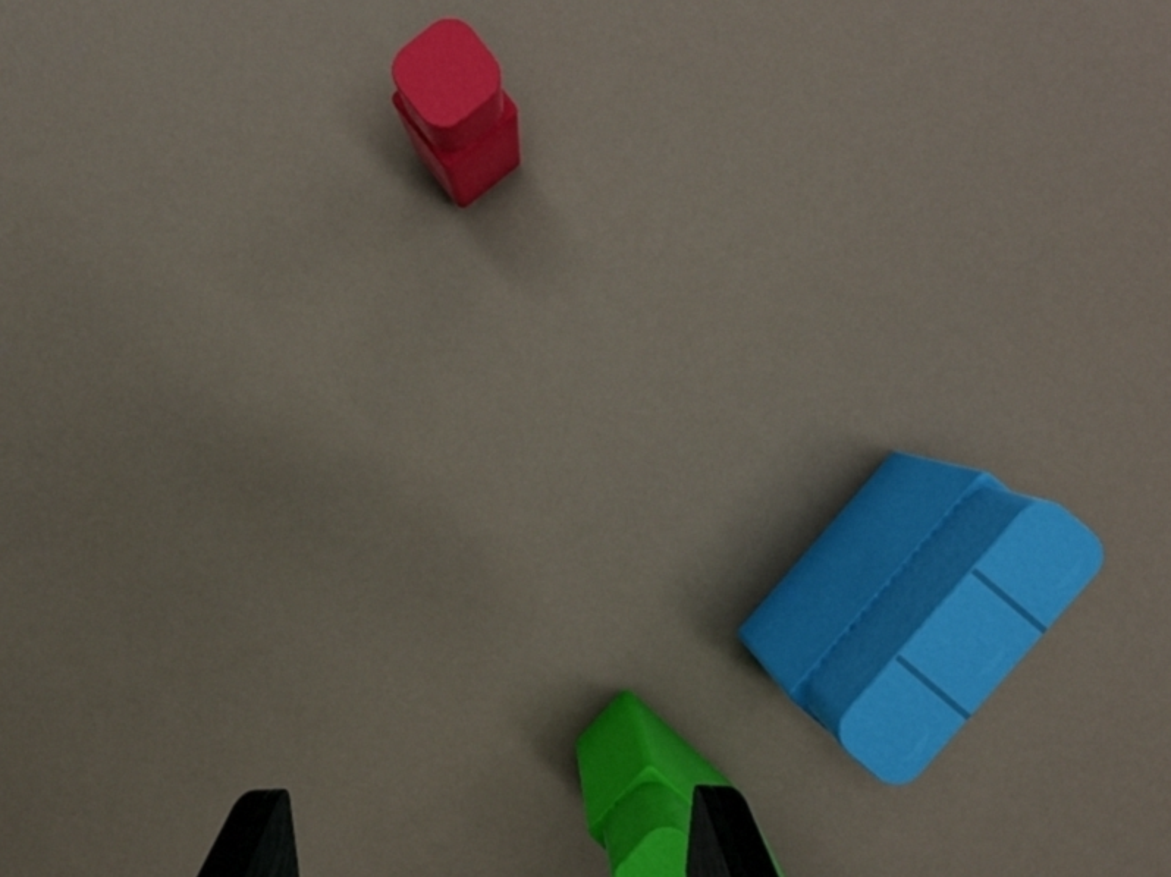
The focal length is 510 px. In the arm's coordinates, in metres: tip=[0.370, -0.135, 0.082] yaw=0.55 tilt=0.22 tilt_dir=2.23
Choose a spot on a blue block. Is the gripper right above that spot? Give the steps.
Blue block: at (944, 638)
Spot straight below the gripper: (513, 549)
Gap right in the image ≈ 0.120 m
Gap up in the image ≈ -0.005 m
Image right, in the arm's axes = (cos(yaw), sin(yaw)) = (cos(0.55), sin(0.55)) = (0.853, 0.523)
Image up, in the arm's axes = (-sin(yaw), cos(yaw)) = (-0.523, 0.853)
Move = gap right × image right + gap up × image up = 0.120 × (0.853, 0.523) + (-0.005) × (-0.523, 0.853) = (0.105, 0.058) m
Target = tip + move = (0.370, -0.135) + (0.105, 0.058) = (0.475, -0.077) m
Length of the move = √(0.105² + 0.058²) = 0.120 m
Lined up (within 0.02 m)? 0.120 ≥ 0.02, so no
